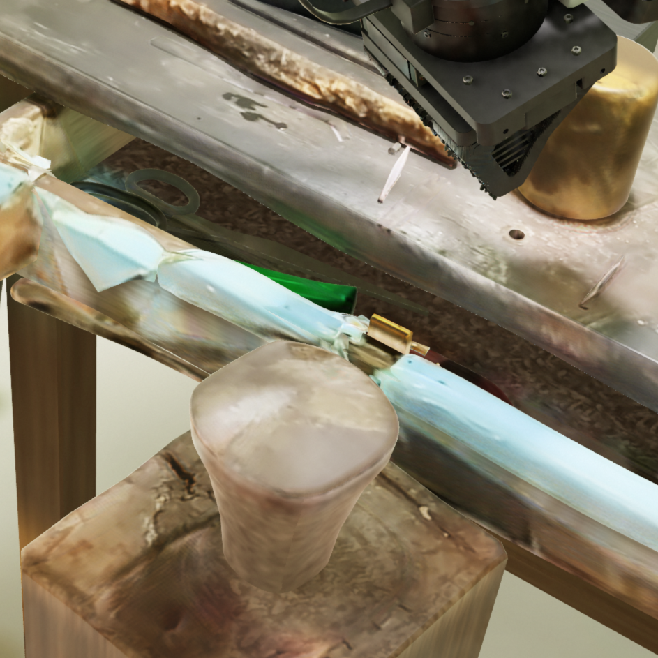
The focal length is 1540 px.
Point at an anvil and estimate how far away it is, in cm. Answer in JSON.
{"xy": [303, 412], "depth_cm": 58.8}
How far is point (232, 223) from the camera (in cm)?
83.7
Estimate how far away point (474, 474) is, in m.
0.699
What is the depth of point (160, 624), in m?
0.616
